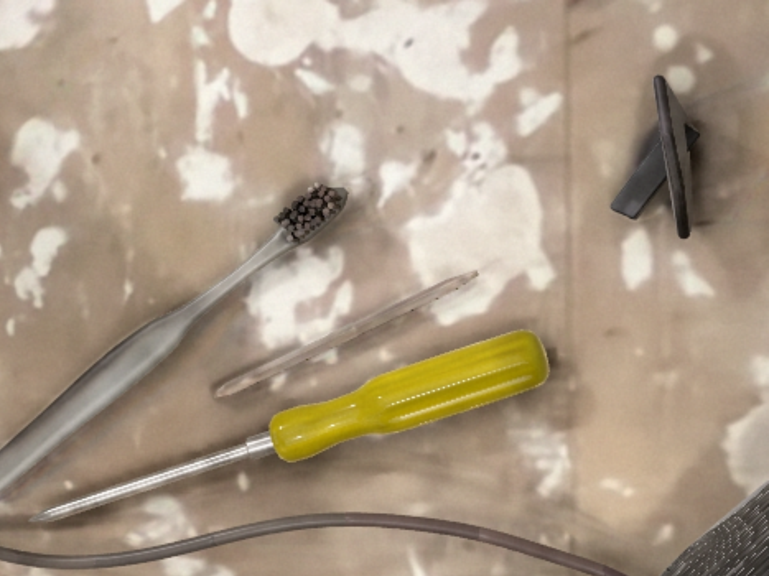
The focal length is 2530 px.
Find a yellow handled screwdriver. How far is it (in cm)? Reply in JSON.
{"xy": [463, 377], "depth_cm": 98.0}
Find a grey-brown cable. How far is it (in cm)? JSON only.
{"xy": [349, 519], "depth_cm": 96.0}
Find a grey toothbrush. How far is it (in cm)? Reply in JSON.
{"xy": [5, 468], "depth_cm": 104.5}
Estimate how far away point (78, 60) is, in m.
1.051
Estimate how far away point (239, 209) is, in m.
1.031
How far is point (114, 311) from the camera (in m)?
1.043
